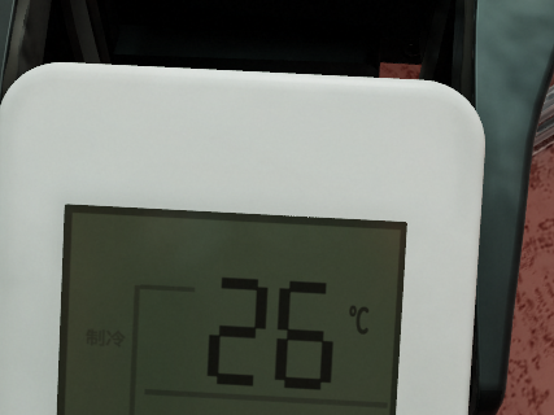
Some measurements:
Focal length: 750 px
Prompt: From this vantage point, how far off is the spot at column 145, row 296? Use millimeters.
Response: Roughly 82 millimeters.

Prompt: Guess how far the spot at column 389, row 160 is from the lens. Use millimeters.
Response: The camera is 81 millimeters from the spot at column 389, row 160.

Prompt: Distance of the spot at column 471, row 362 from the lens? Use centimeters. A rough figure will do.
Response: That's 9 centimeters.

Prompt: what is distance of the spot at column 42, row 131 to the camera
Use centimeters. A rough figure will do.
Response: Its depth is about 8 centimeters.

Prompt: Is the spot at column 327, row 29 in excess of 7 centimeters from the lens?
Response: yes

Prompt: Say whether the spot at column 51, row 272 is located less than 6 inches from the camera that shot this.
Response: yes

